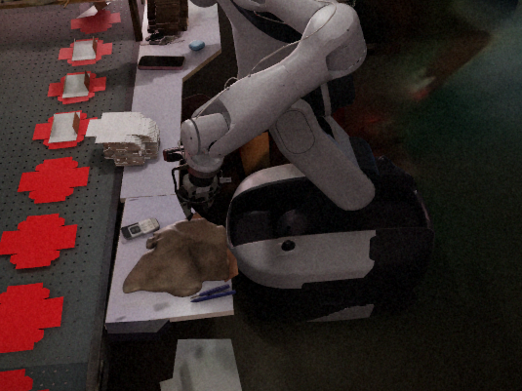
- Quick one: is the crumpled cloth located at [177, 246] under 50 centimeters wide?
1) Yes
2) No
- 1)
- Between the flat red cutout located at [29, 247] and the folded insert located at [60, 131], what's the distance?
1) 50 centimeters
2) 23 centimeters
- 1)
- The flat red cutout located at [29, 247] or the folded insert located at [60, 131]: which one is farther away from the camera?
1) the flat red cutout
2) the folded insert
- 2)
